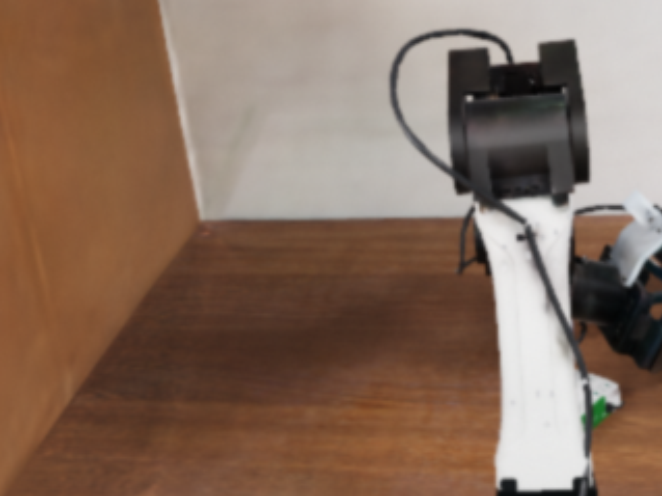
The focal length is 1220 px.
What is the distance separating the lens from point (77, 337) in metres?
1.349

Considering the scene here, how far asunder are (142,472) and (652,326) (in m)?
0.506

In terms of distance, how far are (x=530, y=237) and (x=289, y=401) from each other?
1.780 feet

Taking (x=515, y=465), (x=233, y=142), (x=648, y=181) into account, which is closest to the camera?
(x=515, y=465)

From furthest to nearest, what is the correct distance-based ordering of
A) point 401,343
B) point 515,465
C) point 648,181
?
point 648,181
point 401,343
point 515,465

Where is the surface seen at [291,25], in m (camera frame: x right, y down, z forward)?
(-0.049, -0.277, 1.516)

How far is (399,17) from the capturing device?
1477 mm

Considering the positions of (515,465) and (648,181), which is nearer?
(515,465)

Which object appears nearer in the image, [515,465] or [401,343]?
[515,465]

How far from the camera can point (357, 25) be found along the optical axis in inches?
58.86

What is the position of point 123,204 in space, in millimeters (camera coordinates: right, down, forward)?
(-247, -52, 1460)

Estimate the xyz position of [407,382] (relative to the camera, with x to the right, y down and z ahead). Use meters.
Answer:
(0.080, 0.140, 1.271)

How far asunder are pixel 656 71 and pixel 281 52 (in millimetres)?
463

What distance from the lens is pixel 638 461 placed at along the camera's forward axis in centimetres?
110.8

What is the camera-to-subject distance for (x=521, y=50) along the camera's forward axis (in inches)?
57.44

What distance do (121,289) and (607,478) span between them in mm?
632

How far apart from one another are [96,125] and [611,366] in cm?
62.7

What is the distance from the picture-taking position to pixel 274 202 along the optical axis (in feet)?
5.400

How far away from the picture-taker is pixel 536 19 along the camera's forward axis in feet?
4.711

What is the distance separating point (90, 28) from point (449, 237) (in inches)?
20.08

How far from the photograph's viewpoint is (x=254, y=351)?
4.485 feet

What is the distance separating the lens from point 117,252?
4.738 ft
